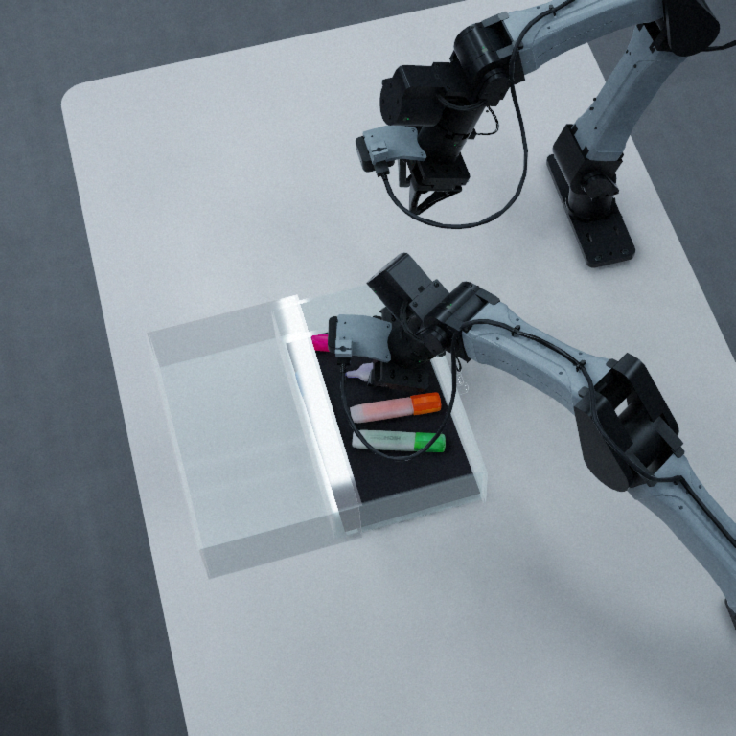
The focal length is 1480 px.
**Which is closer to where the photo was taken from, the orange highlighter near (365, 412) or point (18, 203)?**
The orange highlighter near (365, 412).

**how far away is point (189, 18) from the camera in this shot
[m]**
3.37 m.

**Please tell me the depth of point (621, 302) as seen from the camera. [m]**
2.02 m.

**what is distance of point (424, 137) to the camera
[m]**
1.85 m.

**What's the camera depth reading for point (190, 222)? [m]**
2.12 m.

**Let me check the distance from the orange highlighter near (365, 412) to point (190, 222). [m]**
0.42 m.

